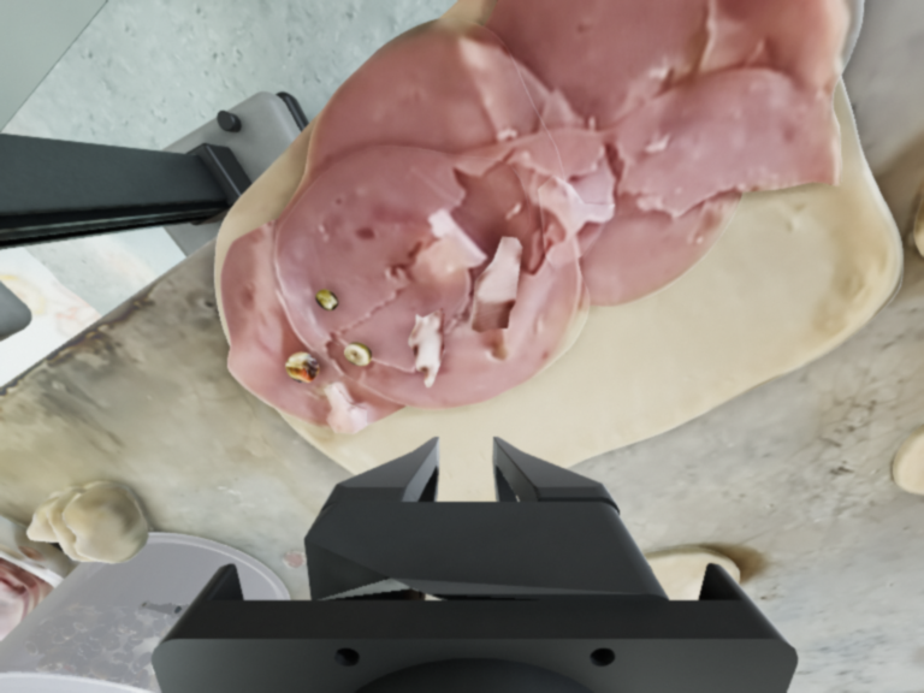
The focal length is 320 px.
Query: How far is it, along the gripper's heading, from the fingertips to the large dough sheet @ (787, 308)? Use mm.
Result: approximately 36 mm
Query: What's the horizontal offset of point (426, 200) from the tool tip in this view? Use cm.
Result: 1.8 cm to the left
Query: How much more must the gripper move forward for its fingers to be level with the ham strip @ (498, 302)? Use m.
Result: approximately 0.027 m
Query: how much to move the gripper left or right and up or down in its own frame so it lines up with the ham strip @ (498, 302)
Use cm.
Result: 1.7 cm to the right, 6.7 cm up
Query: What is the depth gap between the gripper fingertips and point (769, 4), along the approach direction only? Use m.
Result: approximately 0.009 m
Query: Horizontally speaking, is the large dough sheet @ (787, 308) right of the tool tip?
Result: yes
